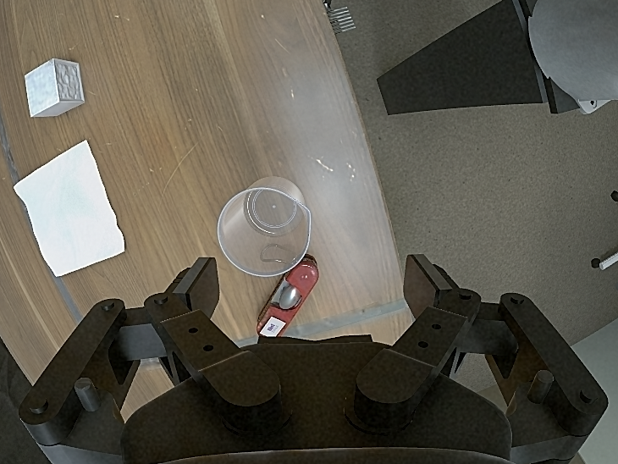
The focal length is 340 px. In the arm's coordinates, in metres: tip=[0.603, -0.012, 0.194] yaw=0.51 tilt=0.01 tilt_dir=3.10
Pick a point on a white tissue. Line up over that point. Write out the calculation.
White tissue: pixel (52, 195)
Going straight down, the gripper lands at: (309, 187)
Gap right in the image ≈ -0.340 m
Gap up in the image ≈ 0.006 m (as if seen from straight overhead; perspective puts the point's pixel below the landing spot)
Image right, in the arm's axes = (cos(yaw), sin(yaw)) = (cos(0.51), sin(0.51)) = (0.873, 0.488)
Image up, in the arm's axes = (-sin(yaw), cos(yaw)) = (-0.488, 0.873)
Move = gap right × image right + gap up × image up = -0.340 × (0.873, 0.488) + 0.006 × (-0.488, 0.873) = (-0.300, -0.161) m
Target = tip + move = (0.603, -0.012) + (-0.300, -0.161) = (0.303, -0.173) m
Length of the move = √((-0.300)² + (-0.161)²) = 0.340 m
Lined up before moving (within 0.02 m)? 0.340 ≥ 0.02, so no
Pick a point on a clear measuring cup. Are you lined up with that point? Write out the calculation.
Clear measuring cup: pixel (262, 217)
Going straight down, the gripper lands at: (309, 187)
Gap right in the image ≈ -0.052 m
Gap up in the image ≈ -0.032 m
Image right, in the arm's axes = (cos(yaw), sin(yaw)) = (cos(0.51), sin(0.51)) = (0.873, 0.488)
Image up, in the arm's axes = (-sin(yaw), cos(yaw)) = (-0.488, 0.873)
Move = gap right × image right + gap up × image up = -0.052 × (0.873, 0.488) + (-0.032) × (-0.488, 0.873) = (-0.030, -0.053) m
Target = tip + move = (0.603, -0.012) + (-0.030, -0.053) = (0.573, -0.065) m
Length of the move = √((-0.030)² + (-0.053)²) = 0.061 m
Lined up (within 0.02 m)? 0.061 ≥ 0.02, so no
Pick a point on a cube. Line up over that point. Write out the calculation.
Cube: pixel (59, 86)
Going straight down, the gripper lands at: (309, 187)
Gap right in the image ≈ -0.274 m
Gap up in the image ≈ 0.136 m
Image right, in the arm's axes = (cos(yaw), sin(yaw)) = (cos(0.51), sin(0.51)) = (0.873, 0.488)
Image up, in the arm's axes = (-sin(yaw), cos(yaw)) = (-0.488, 0.873)
Move = gap right × image right + gap up × image up = -0.274 × (0.873, 0.488) + 0.136 × (-0.488, 0.873) = (-0.306, -0.015) m
Target = tip + move = (0.603, -0.012) + (-0.306, -0.015) = (0.297, -0.027) m
Length of the move = √((-0.306)² + (-0.015)²) = 0.306 m
Lined up before moving (within 0.02 m)? 0.306 ≥ 0.02, so no
